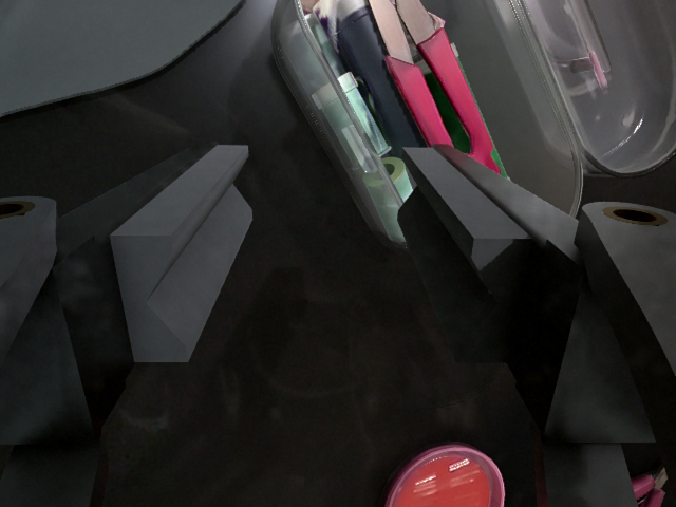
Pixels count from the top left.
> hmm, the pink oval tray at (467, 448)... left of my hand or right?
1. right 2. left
1. right
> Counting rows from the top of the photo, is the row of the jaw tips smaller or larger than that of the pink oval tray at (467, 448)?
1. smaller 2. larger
1. smaller
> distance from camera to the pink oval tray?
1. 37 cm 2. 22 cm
2. 22 cm
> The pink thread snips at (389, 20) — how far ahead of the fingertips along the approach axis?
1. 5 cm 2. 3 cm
1. 5 cm
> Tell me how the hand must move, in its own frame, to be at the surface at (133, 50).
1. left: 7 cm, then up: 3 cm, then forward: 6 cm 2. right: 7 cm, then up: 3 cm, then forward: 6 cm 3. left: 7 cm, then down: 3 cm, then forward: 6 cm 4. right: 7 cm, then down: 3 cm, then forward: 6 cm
1. left: 7 cm, then up: 3 cm, then forward: 6 cm
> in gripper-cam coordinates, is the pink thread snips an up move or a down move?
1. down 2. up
2. up
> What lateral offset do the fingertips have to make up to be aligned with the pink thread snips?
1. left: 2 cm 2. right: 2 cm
2. right: 2 cm
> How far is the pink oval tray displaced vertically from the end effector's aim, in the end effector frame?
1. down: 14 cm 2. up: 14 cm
1. down: 14 cm
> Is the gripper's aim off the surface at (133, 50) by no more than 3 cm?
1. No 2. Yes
1. No
